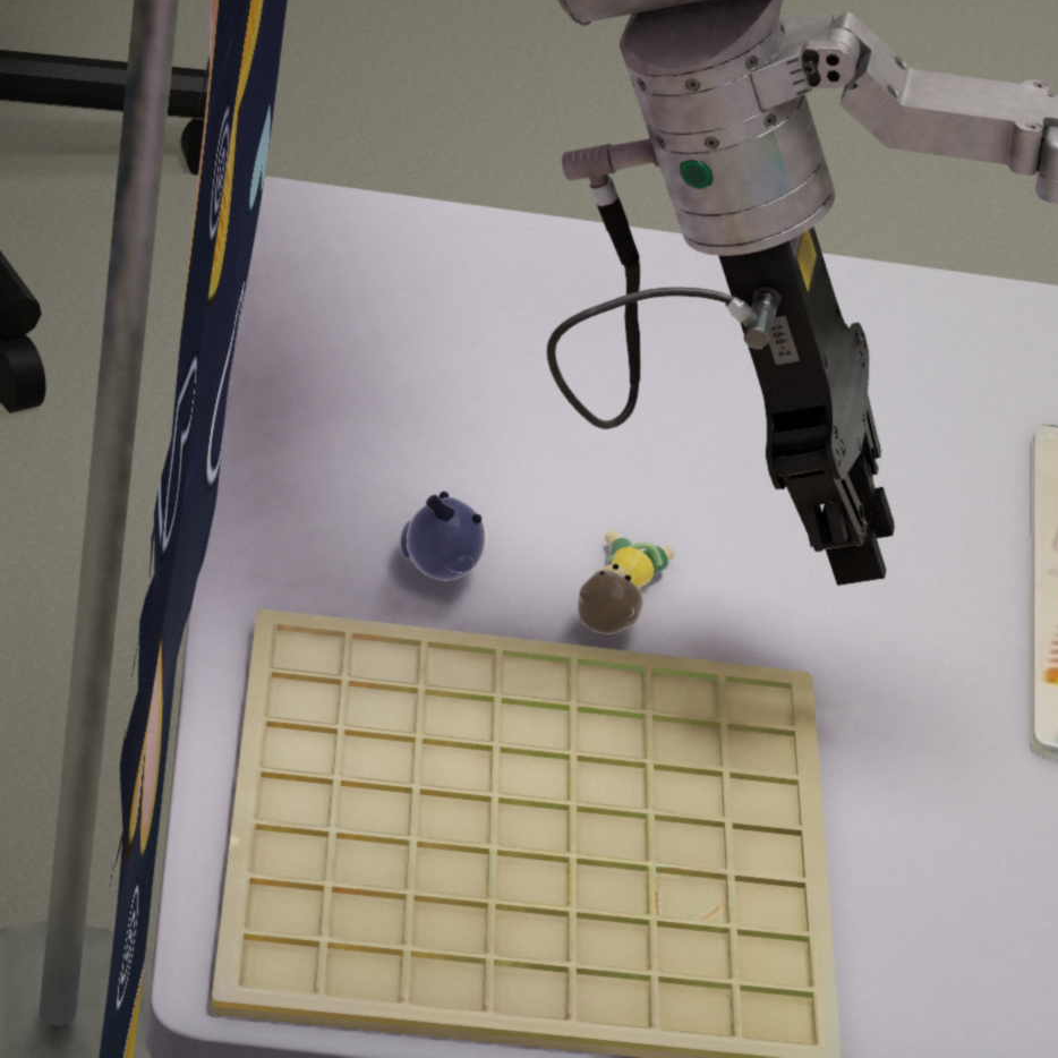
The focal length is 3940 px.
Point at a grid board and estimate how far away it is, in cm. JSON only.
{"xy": [511, 867], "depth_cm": 142.3}
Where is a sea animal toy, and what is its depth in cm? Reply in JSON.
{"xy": [432, 538], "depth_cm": 153.4}
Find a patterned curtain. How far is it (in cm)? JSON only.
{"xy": [236, 127], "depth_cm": 143.1}
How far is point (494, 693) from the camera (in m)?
1.495
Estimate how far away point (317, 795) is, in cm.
143.6
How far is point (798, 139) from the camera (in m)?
1.371
